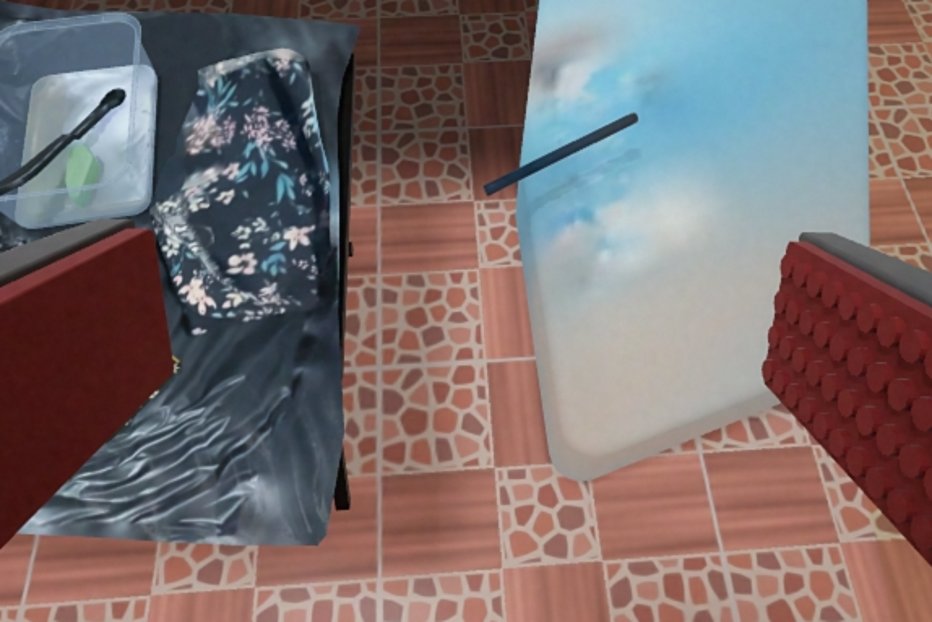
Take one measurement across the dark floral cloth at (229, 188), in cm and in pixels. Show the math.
True size: about 15.4 cm
Edge pixels: (151, 203), (329, 170)
Size in the image = sqrt((329 - 151)^2 + (203 - 170)^2) = 181 px
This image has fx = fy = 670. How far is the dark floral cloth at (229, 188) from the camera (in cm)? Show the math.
Distance from the camera = focal length * true size / size in the image = 670 * 15.4 / 181 = 57.0 cm
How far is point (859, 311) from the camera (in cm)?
7.2
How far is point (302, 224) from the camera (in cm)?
57.1
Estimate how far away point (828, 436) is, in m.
0.079
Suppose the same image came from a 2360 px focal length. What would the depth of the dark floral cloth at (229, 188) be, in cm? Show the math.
Distance from the camera = focal length * true size / size in the image = 2360 * 15.4 / 181 = 200.8 cm
